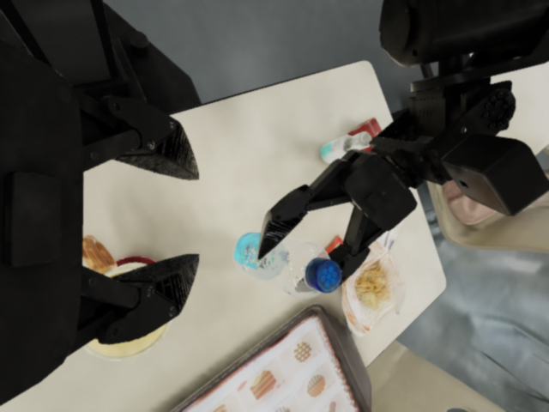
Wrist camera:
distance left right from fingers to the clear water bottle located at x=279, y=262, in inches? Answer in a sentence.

The side offset from the fingertips to the clear water bottle located at x=279, y=262 works out to 2.1 inches to the right.

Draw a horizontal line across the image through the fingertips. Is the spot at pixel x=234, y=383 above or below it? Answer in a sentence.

The spot at pixel x=234, y=383 appears below the fingertips in the image.

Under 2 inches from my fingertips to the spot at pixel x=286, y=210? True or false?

False

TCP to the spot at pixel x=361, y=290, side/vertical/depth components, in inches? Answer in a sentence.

I can touch the spot at pixel x=361, y=290 with my fingertips by moving 6.9 inches to the right, 5.7 inches down and 13.6 inches forward.

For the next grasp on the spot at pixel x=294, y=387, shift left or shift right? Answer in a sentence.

Compared with the jaws, the spot at pixel x=294, y=387 is off to the right.

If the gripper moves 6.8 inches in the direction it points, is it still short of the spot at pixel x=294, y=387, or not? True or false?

True

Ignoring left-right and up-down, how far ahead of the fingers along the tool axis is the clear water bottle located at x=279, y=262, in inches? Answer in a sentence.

Projected onto the approach axis, the distance from the fingertips to the clear water bottle located at x=279, y=262 comes to 2.8 inches.

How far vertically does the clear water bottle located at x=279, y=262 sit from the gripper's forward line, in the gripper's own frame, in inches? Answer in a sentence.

In the gripper frame, the vertical correction needed to align with the clear water bottle located at x=279, y=262 is 1.8 inches down.

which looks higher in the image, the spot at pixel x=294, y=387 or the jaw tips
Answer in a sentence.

In the image, the jaw tips appear higher than the spot at pixel x=294, y=387.

